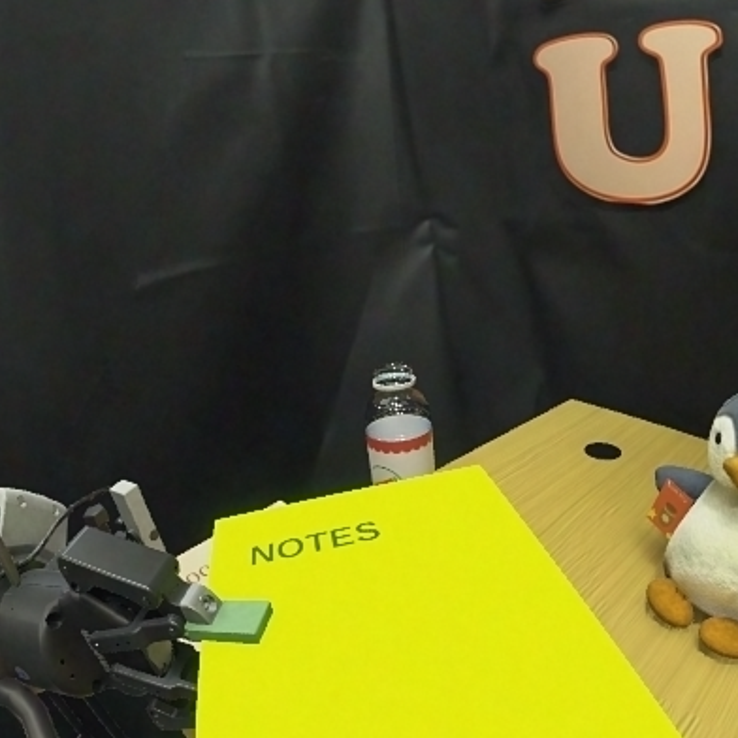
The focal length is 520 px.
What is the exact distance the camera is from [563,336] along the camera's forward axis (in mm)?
1037

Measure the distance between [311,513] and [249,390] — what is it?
0.666 meters

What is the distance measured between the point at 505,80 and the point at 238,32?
48.7 centimetres

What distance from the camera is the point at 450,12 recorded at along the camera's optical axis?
90.8 centimetres

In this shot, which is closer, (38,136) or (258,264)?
(38,136)

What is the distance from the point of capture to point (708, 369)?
705 millimetres

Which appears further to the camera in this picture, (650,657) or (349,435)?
(349,435)

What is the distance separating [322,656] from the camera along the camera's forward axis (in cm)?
19.4

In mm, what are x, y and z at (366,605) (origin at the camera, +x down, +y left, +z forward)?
(107, 3, 221)

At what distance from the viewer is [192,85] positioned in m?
0.773

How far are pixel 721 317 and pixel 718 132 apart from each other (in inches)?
11.08

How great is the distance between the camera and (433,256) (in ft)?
3.372

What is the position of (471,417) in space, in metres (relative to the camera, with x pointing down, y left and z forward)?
(0.103, -0.224, 1.127)

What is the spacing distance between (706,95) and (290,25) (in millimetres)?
726

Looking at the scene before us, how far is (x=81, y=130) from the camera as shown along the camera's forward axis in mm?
679

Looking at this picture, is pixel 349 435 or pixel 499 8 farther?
pixel 349 435

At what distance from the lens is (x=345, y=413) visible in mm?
1077
